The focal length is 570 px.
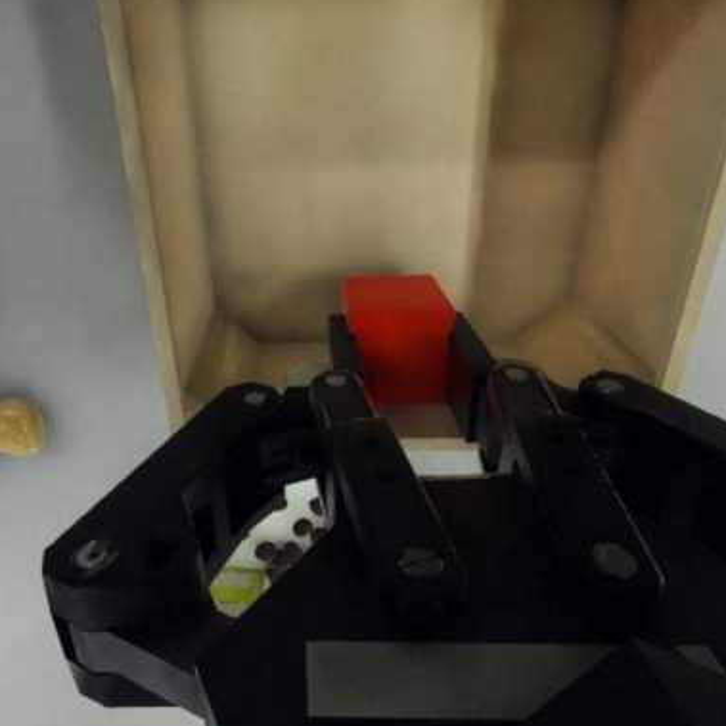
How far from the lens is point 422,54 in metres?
0.161

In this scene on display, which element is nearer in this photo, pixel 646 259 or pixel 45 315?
pixel 646 259

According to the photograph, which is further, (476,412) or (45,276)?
(45,276)

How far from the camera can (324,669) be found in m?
0.069

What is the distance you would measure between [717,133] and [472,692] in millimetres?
123

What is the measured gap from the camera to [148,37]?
11.8cm

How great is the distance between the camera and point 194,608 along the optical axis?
8.4cm

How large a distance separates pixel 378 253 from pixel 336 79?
56 millimetres

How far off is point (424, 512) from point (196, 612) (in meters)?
0.037

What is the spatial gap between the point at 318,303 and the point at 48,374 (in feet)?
0.356

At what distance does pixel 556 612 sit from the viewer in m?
0.079

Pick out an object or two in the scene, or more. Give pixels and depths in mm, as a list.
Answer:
- red cube [391, 305]: 157 mm

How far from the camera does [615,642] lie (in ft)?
0.249

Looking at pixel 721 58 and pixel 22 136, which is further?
pixel 22 136

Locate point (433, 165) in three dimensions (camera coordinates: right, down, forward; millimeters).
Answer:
(21, -62, 177)

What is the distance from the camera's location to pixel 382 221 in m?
0.184

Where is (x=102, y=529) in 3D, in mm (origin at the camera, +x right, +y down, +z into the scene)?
(-41, 25, 86)

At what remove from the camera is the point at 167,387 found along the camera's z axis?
5.65 inches
